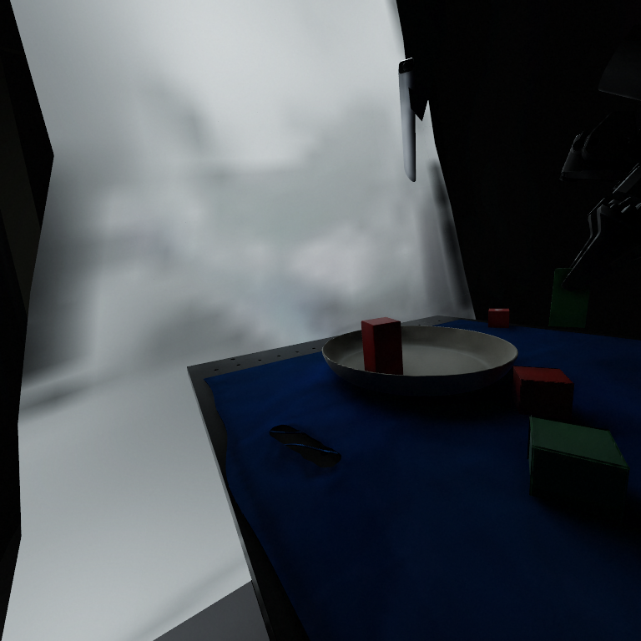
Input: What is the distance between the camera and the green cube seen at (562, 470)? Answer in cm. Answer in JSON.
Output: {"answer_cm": 12.8}
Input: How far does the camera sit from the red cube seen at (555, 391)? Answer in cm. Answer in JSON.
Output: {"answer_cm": 19.7}
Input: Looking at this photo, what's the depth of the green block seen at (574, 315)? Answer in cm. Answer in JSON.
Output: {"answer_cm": 28.6}
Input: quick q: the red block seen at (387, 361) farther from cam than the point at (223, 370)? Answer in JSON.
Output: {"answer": false}
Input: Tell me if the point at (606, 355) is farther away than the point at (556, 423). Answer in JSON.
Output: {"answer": true}
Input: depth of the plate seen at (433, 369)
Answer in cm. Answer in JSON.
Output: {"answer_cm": 30.0}
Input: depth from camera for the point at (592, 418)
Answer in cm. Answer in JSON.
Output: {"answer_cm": 19.6}
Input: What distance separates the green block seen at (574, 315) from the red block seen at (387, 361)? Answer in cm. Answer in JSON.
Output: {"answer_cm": 19.8}
